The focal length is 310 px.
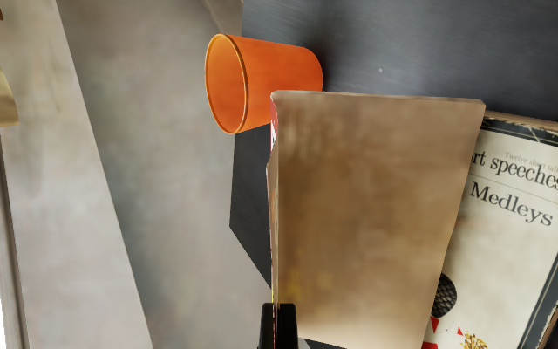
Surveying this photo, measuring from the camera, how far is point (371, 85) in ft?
0.751

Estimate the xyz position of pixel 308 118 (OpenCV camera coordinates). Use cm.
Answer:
(1.6, -3.1, 16.8)

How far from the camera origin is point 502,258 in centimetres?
16.1

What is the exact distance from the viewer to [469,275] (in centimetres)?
17.8

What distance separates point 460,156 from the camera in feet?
0.502

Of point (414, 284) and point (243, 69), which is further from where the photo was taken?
point (243, 69)

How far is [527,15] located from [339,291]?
0.602 feet

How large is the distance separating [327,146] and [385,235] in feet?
0.211

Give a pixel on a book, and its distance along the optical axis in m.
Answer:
(374, 263), 0.193 m

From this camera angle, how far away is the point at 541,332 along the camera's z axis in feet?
0.494

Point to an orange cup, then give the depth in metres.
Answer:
(251, 63), 0.218 metres

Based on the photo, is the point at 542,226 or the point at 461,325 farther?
the point at 461,325

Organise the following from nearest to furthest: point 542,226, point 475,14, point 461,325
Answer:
point 542,226
point 475,14
point 461,325

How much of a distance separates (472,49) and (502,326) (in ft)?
0.497

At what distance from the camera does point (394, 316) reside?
203mm

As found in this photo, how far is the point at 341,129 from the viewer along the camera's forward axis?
16.6 centimetres

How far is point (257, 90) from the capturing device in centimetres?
22.2

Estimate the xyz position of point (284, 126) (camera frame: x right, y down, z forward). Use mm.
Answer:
(3, -27, 173)

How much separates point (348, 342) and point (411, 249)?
0.093 m
